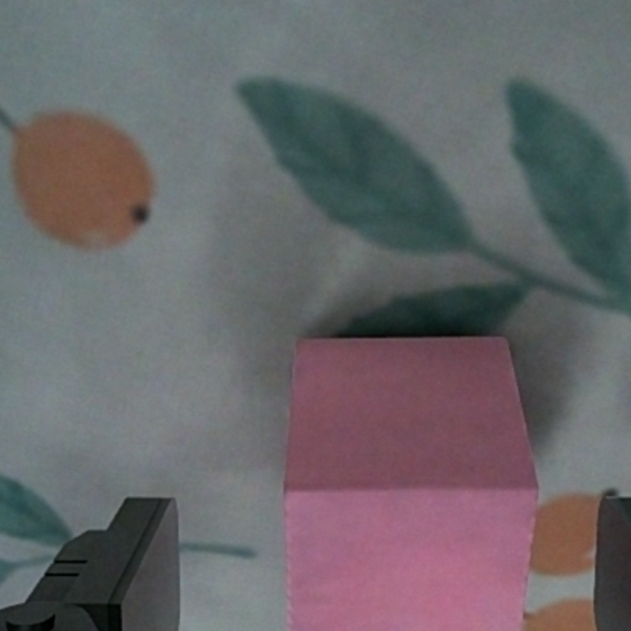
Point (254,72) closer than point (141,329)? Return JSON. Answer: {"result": true}
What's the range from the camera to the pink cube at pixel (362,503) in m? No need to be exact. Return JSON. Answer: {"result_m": 0.14}
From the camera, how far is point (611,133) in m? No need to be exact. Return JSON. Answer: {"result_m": 0.15}
